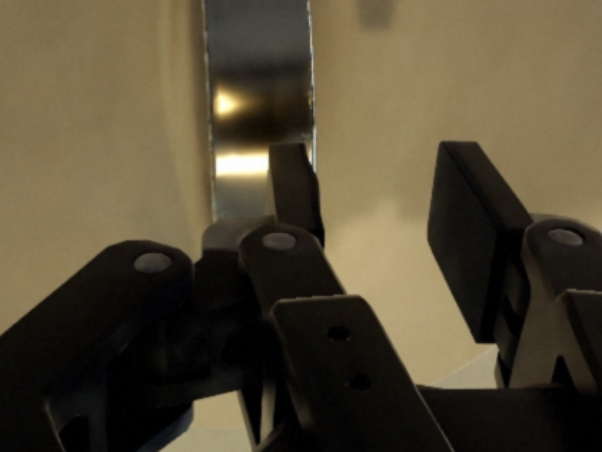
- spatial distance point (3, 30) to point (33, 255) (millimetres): 60
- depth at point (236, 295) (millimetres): 127
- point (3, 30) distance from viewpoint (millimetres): 207
